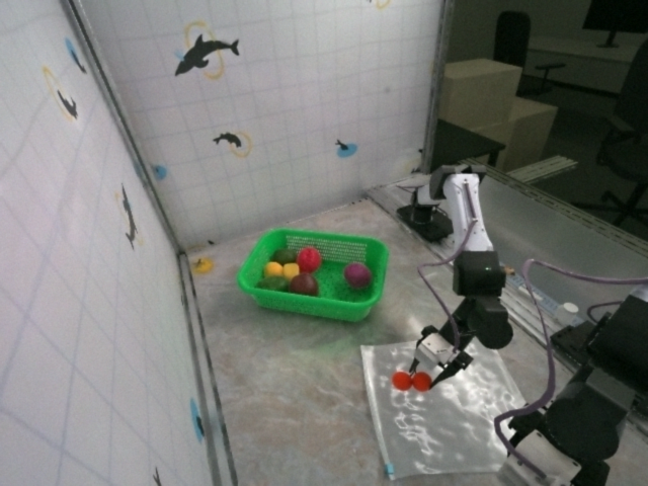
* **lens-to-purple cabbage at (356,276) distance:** 87.6 centimetres.
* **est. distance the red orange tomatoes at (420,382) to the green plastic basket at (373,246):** 39.6 centimetres.
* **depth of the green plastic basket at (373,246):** 94.7 centimetres.
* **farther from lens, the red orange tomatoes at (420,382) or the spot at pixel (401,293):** The spot at pixel (401,293).
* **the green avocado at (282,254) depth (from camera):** 98.2 centimetres.
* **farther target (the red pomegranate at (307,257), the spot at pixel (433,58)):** The spot at pixel (433,58).
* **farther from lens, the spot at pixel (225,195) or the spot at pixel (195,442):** The spot at pixel (225,195).
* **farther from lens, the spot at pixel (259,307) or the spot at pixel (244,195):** The spot at pixel (244,195).
